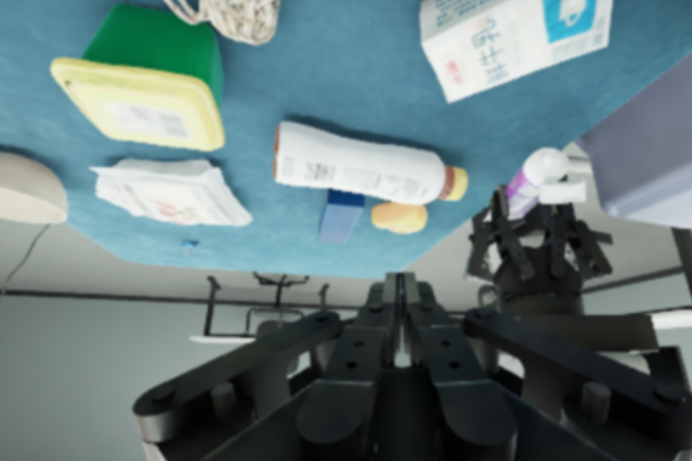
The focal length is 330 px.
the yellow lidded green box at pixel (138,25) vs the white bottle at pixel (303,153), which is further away white bottle
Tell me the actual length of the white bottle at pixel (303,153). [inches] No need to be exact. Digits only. 8
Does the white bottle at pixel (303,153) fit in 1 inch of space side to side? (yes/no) No
